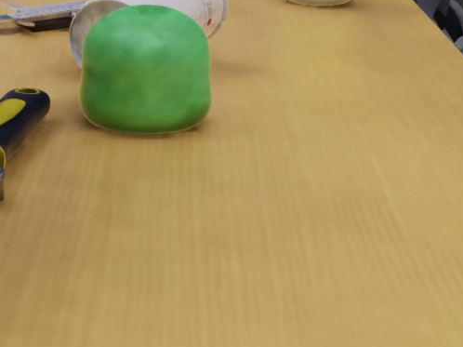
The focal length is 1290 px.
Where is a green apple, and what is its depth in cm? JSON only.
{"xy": [162, 61], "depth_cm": 76.0}
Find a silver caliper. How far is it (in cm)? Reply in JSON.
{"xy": [62, 12], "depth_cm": 102.3}
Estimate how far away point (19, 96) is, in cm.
76.1
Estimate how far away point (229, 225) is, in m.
0.64
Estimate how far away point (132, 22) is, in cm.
76.9
